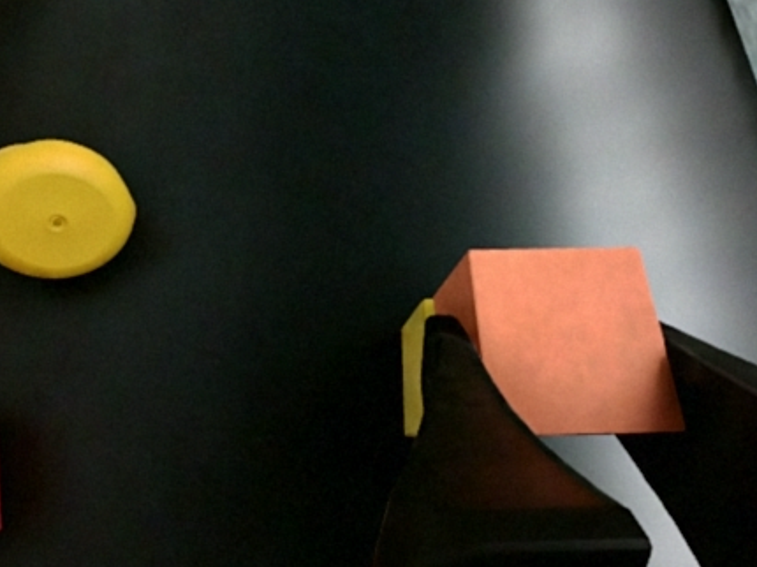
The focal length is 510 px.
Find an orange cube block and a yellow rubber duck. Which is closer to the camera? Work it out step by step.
Orange cube block: at (543, 360), depth ≈ 9.3 cm
Yellow rubber duck: at (88, 210), depth ≈ 16.3 cm
Compare the depths: 9.3 < 16.3
Closer to the camera: orange cube block
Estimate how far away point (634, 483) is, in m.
0.156
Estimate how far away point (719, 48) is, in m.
0.218
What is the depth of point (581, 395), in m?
0.091
